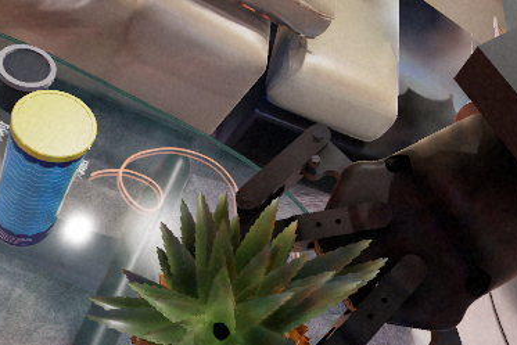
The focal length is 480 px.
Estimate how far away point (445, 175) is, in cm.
20.4
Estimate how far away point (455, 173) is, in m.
0.203
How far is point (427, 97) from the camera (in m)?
1.429
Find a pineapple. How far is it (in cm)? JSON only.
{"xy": [240, 331], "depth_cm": 16.6}
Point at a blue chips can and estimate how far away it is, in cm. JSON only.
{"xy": [25, 204], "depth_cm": 45.9}
